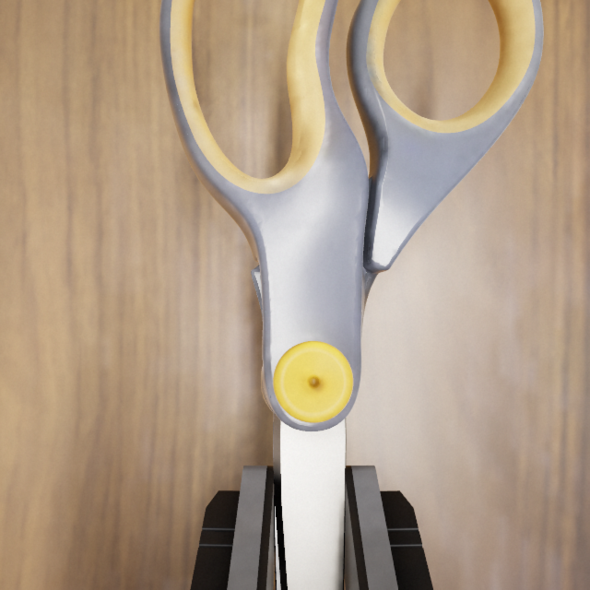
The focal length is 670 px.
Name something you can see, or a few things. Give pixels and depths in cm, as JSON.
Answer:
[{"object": "grey scissors", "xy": [314, 368], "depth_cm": 13.5}]

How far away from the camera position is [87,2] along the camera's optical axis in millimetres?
235

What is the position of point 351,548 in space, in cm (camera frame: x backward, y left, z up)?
(-12.6, -1.1, -4.8)

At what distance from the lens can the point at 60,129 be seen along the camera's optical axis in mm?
233

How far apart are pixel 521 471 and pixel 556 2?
0.162m

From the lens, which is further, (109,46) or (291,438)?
(109,46)

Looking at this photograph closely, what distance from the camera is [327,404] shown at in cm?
13.4

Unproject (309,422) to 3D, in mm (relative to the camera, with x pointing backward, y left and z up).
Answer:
(-134, -3, -25)

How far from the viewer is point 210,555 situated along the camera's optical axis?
0.411ft

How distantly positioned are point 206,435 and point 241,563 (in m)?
0.111

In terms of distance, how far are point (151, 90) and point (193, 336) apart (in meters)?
0.086

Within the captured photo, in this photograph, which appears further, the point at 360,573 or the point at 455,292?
the point at 455,292

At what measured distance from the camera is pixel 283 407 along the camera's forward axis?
5.25 inches

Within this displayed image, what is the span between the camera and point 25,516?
0.227 m

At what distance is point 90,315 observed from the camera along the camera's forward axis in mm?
230

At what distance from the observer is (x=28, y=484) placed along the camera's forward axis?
22.7cm

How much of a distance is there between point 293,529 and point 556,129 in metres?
0.167

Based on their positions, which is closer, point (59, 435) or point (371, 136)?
point (371, 136)
